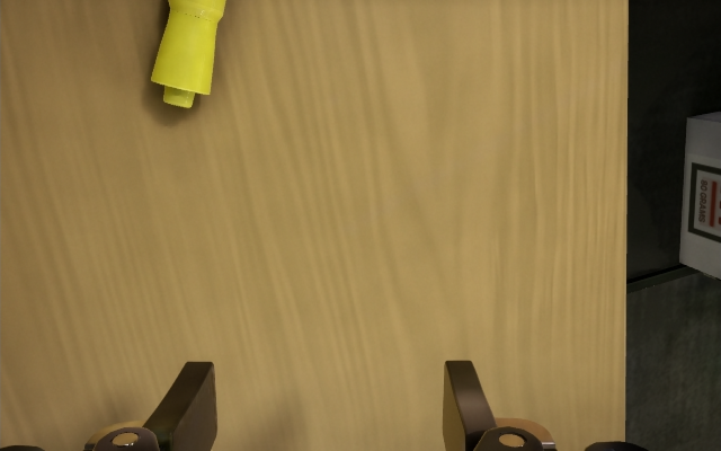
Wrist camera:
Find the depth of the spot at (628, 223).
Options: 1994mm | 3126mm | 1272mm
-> 1272mm
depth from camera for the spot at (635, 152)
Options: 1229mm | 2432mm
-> 1229mm
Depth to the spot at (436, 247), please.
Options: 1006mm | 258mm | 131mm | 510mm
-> 258mm
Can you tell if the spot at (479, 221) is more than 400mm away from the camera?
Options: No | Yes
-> No
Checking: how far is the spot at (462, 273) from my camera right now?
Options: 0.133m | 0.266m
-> 0.266m
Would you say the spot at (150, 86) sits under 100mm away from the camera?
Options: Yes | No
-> No
